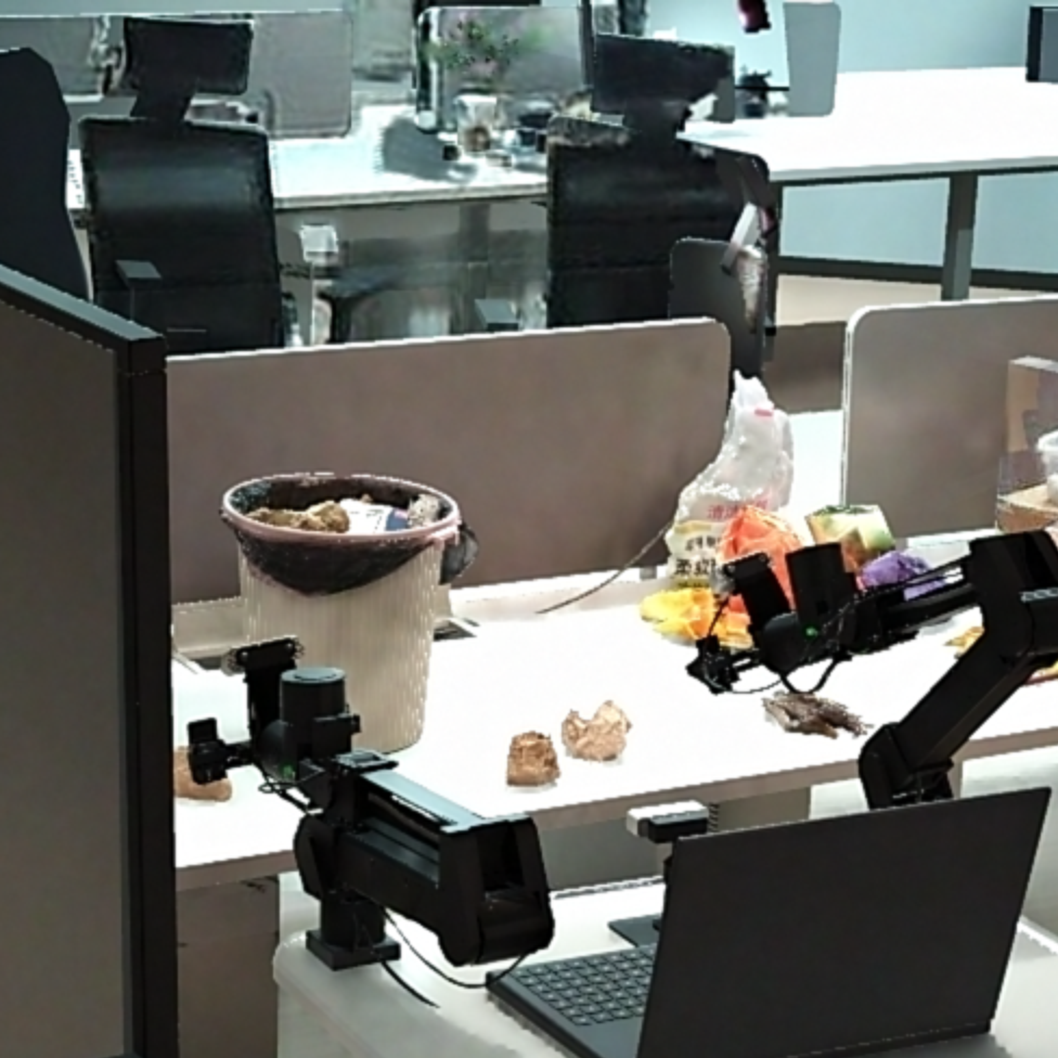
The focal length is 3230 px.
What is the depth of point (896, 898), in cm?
267.9
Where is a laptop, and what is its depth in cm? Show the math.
Location: (942, 905)
Opposite edges: (495, 997), (1023, 901)
Apparent span = sqrt((1023 - 495)^2 + (997 - 901)^2) = 537 px
Actual span: about 46.7 cm
Depth = focal length * actual span / apparent span = 3230 * 46.7 / 537 = 280.9 cm
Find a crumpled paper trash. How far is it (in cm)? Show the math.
Location: (601, 733)
Opposite edges: (561, 740), (633, 724)
Apparent span = sqrt((633 - 561)^2 + (740 - 724)^2) = 74 px
Actual span: about 8.0 cm
Depth = focal length * actual span / apparent span = 3230 * 8.0 / 74 = 349.2 cm
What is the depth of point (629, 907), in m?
3.08
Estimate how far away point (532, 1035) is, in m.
2.78
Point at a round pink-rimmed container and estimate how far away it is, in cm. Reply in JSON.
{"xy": [447, 532], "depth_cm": 340.4}
